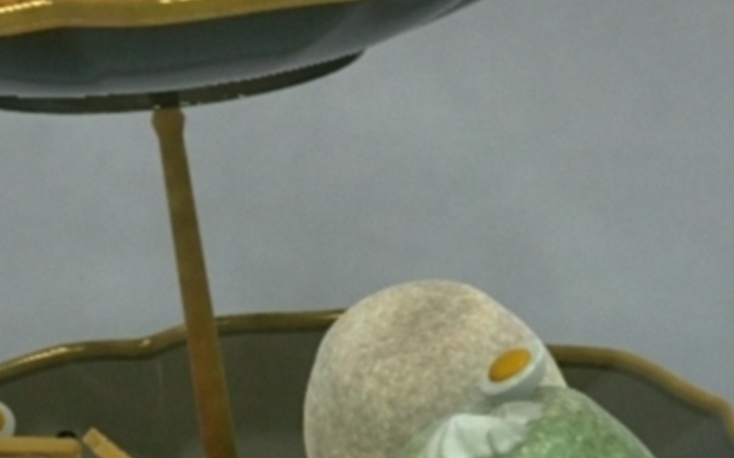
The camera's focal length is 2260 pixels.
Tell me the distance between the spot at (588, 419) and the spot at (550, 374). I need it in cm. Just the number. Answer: 6.2
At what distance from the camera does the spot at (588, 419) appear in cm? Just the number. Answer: 40.0
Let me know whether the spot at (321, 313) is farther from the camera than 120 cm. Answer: nope
